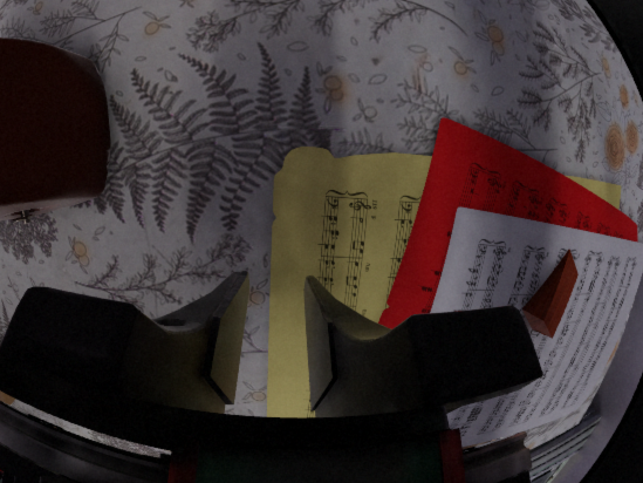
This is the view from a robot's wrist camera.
The camera is separated from the reddish brown block at 548,305 by 7.0 inches.
The distance from the surface at 190,458 to the reddish brown block at 548,305 is 9.1 inches.
Comparing the surface at 583,294 with the surface at 190,458, the nearer to the camera is the surface at 190,458.
